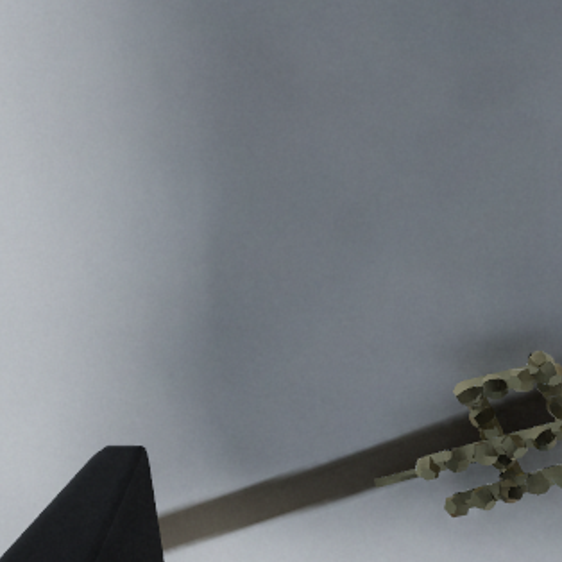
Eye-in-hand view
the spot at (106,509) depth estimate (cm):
10.0
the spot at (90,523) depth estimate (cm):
9.8
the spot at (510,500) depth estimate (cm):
13.1
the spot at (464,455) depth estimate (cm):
12.9
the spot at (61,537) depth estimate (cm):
9.6
